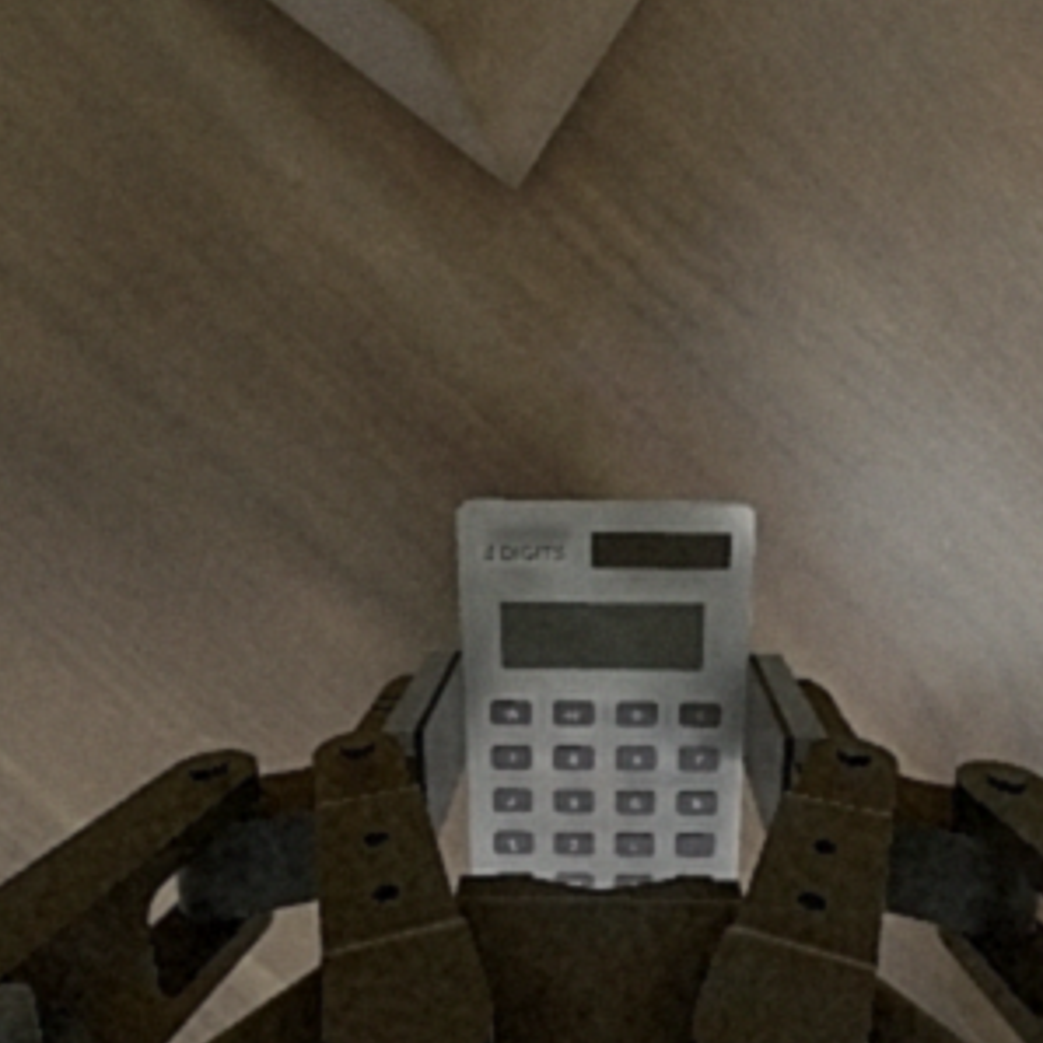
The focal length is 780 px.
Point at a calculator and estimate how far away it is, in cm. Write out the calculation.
Position in the image: (554, 715)
Opposite edges: (466, 694), (745, 694)
Size in the image = 745 − 466 = 279 px
Actual size ≈ 5.3 cm
Distance from the camera = focal length × actual size / size in the image = 780 × 5.3 / 279 = 14.8 cm
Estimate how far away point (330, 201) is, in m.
0.173
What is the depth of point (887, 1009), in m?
0.068
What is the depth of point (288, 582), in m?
0.195
